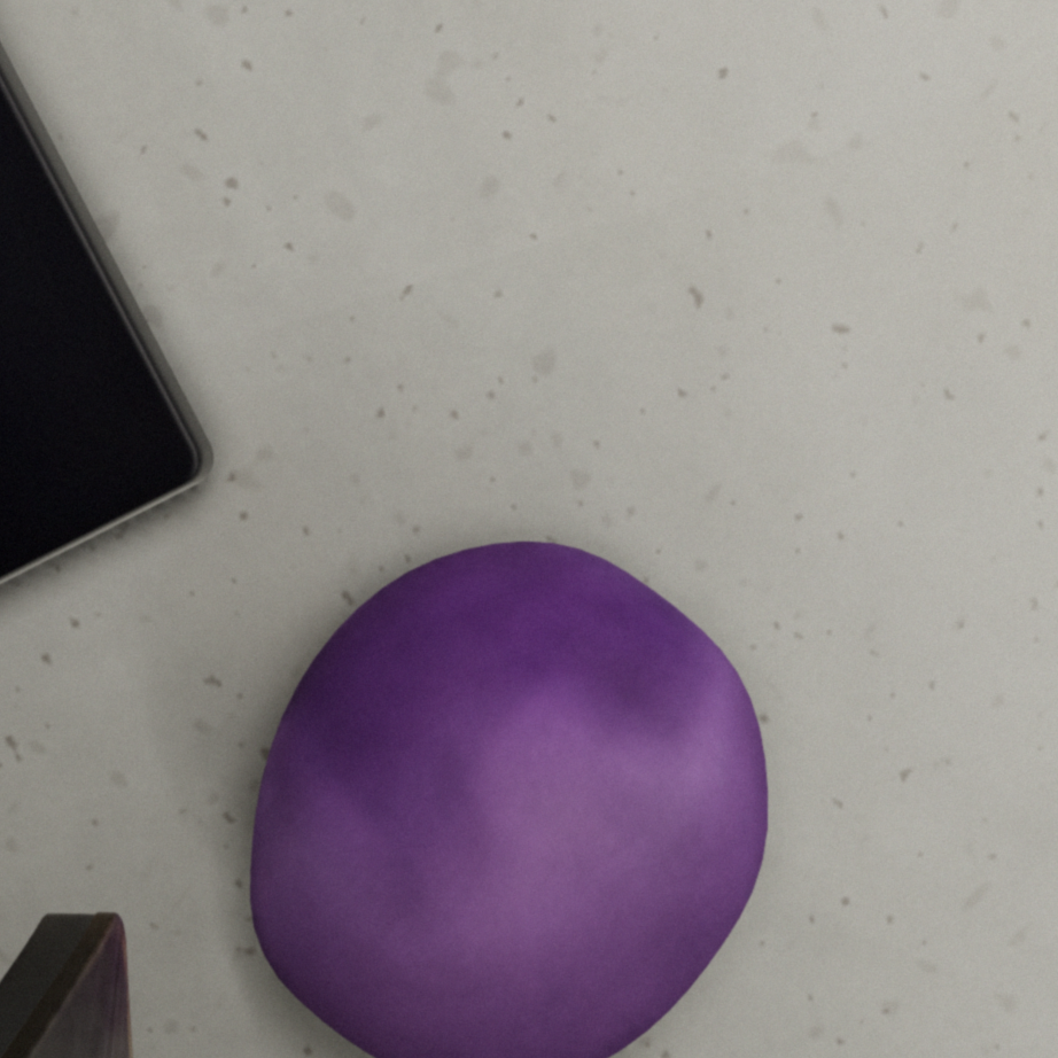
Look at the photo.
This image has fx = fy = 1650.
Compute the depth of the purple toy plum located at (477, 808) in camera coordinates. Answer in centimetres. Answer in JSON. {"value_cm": 22.6}
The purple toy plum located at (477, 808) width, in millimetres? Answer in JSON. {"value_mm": 74}
